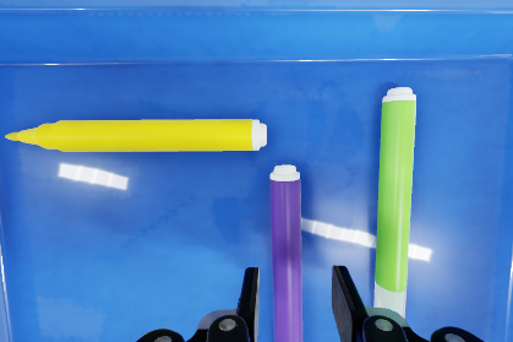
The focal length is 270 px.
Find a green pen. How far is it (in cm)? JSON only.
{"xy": [400, 161], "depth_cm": 12.7}
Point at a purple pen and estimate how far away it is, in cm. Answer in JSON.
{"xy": [284, 179], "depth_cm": 12.7}
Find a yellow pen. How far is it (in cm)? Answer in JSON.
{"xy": [243, 140], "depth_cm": 12.5}
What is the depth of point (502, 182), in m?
0.144
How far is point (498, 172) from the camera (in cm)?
14.4
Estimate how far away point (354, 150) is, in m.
0.141
